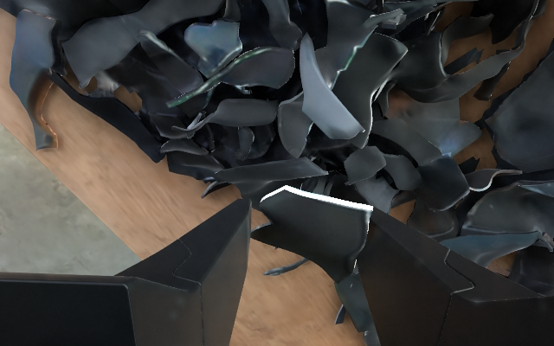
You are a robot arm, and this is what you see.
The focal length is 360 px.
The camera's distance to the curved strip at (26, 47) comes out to 18 cm.
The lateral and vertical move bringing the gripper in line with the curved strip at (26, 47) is 13 cm to the left and 4 cm up.
